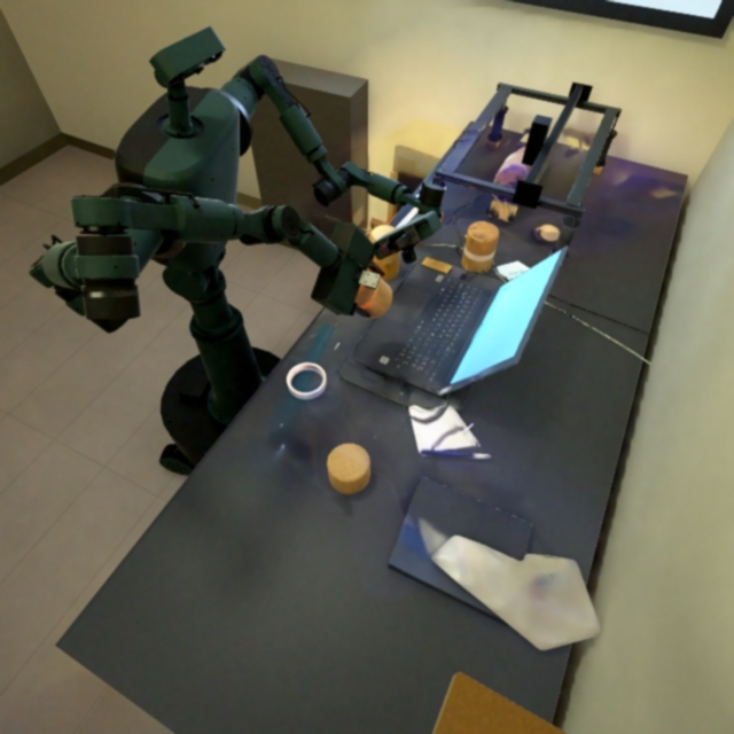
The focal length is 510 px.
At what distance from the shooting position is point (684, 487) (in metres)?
0.77

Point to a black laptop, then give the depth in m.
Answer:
[432, 317], 1.298 m

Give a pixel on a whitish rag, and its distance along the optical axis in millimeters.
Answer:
(530, 591), 900 millimeters

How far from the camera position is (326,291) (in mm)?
907

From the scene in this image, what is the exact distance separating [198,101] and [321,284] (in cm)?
52.7

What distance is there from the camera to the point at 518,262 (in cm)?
146.2

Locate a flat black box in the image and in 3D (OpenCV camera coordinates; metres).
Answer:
(429, 529), at (0.121, 0.313, 0.979)

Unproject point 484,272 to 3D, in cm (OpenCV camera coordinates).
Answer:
(32.9, -26.5, 142.2)

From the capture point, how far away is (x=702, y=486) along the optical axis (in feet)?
2.33

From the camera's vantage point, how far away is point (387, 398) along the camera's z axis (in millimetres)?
1169

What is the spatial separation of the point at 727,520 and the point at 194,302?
1227 millimetres

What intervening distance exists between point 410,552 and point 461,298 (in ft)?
2.21

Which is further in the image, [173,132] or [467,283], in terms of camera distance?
[467,283]

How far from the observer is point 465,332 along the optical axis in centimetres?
126.8

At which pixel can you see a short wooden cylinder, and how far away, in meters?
[352,457], 1.029 meters

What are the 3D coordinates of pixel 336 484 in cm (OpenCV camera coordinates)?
(-6.2, 23.8, 102.7)

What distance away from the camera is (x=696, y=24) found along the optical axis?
1.44 m

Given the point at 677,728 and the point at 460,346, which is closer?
the point at 677,728

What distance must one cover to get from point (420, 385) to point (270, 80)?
33.59 inches

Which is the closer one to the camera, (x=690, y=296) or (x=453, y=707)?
(x=453, y=707)

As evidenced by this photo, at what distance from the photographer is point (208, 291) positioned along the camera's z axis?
136.2cm
